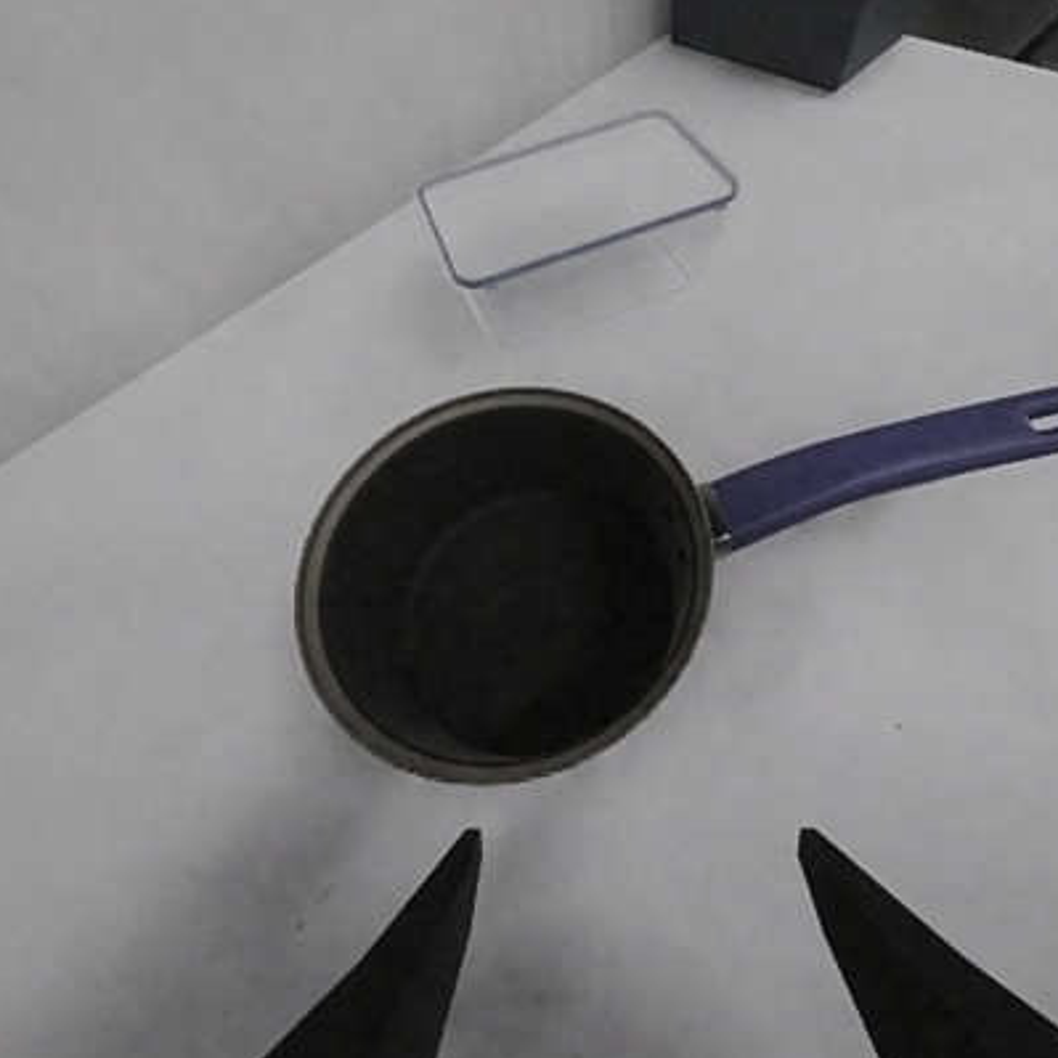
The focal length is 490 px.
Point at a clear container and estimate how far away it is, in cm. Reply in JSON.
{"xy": [611, 303], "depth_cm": 35.9}
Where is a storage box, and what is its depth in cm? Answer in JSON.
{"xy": [799, 11], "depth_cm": 46.5}
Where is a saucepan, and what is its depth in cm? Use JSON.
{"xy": [592, 592], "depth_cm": 28.0}
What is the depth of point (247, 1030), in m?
0.21
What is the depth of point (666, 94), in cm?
52.3
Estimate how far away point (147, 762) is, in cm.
26.2
